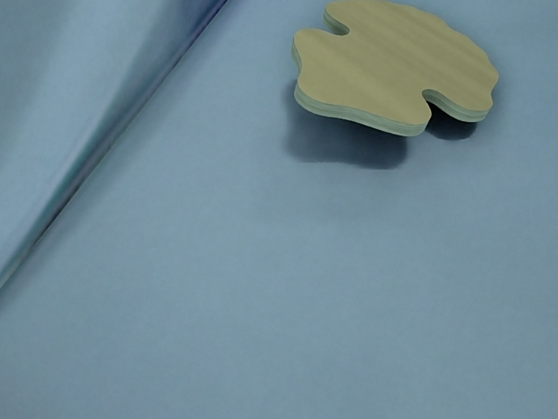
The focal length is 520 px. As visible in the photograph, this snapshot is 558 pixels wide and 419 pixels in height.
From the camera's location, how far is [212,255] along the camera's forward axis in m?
0.132

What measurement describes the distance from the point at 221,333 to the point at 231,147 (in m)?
0.055

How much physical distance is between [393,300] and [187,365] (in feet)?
0.161

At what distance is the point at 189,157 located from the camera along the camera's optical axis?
15.0 cm

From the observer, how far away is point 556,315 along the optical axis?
115mm

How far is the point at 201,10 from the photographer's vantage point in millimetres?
178

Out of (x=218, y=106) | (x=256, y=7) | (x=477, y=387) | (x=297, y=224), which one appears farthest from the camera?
(x=256, y=7)

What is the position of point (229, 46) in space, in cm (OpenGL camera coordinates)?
(-1.7, 5.4, -17.2)

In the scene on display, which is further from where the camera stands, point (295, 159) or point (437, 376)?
point (295, 159)

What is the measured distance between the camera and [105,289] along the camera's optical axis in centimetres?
13.1

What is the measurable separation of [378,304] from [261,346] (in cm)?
2.8

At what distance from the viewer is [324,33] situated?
0.141 metres

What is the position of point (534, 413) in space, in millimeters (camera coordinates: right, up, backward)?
(50, -40, -105)

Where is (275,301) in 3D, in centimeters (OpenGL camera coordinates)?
(-0.1, -2.1, -12.4)

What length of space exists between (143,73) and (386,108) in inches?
3.17

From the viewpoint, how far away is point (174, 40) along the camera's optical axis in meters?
0.171

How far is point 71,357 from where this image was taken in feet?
0.402

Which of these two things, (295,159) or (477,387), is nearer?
(477,387)

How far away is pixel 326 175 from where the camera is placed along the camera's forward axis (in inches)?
5.53

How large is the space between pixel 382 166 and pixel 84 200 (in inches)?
3.28

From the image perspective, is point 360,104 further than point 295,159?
No

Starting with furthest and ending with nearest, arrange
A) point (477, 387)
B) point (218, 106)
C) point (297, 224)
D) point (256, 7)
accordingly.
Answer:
point (256, 7) → point (218, 106) → point (297, 224) → point (477, 387)

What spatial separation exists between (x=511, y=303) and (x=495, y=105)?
0.190ft
